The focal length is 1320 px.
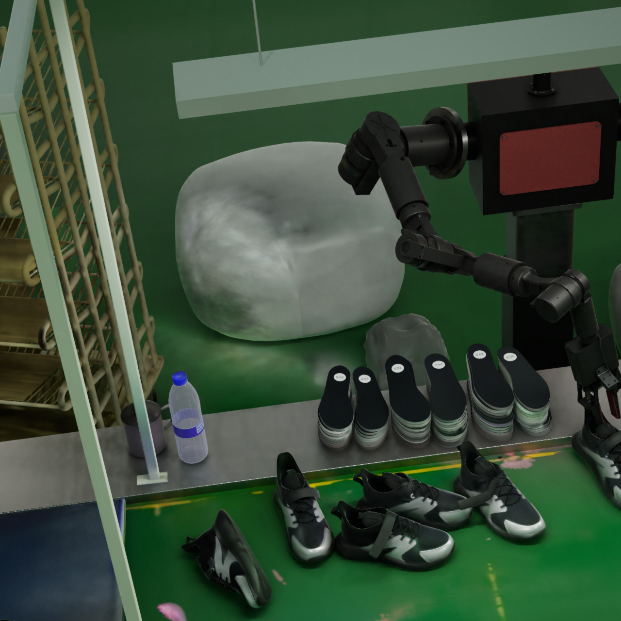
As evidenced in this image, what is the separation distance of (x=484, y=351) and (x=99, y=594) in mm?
1011

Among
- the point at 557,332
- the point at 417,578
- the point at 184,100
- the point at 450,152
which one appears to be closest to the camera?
the point at 184,100

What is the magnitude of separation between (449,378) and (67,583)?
943 mm

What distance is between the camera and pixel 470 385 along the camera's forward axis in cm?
298.4

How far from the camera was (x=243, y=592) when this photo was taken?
100.98 inches

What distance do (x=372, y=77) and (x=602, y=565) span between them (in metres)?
1.182

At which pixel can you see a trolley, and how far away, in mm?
(105, 377), 4093 mm

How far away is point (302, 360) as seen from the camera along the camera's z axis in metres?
4.351

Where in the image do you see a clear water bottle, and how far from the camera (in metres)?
[183,400], 2.811 metres

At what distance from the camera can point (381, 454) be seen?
289.1cm

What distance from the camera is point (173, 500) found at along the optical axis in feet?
9.393

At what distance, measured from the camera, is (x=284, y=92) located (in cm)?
194.7

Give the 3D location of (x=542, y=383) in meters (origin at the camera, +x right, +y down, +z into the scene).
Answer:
(0.508, 0.159, 2.901)

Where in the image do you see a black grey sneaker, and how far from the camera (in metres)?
(501, 509), 2.688 metres

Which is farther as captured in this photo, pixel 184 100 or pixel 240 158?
pixel 240 158

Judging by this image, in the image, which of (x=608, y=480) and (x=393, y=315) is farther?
(x=393, y=315)

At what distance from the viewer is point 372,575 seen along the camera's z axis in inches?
104.15

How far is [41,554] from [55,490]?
0.189 metres

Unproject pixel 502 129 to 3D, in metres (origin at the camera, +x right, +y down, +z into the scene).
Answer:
(0.434, -0.410, 2.990)

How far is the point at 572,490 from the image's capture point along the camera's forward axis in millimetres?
2787
